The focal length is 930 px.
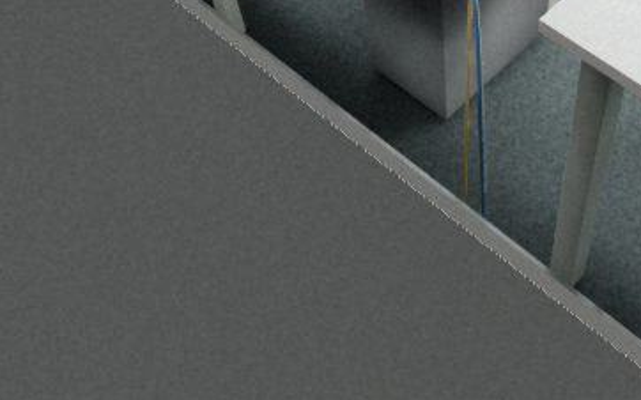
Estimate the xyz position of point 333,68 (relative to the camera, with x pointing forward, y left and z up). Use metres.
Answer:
(2.147, -0.031, 0.303)

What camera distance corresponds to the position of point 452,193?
1937mm

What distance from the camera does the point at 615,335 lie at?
5.531 feet

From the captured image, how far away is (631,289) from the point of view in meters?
1.773

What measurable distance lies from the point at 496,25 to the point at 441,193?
0.383m

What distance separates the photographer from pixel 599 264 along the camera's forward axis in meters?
1.809

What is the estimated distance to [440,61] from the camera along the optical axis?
1.861 meters

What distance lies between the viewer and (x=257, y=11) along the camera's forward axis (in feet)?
7.433

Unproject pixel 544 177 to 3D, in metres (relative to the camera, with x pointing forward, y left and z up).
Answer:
(1.924, -0.470, 0.045)

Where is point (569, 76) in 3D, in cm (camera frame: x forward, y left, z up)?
(204.6, -56.1, 27.6)

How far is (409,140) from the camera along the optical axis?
2018 millimetres

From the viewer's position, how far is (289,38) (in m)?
2.210

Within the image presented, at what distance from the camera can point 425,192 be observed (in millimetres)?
1920
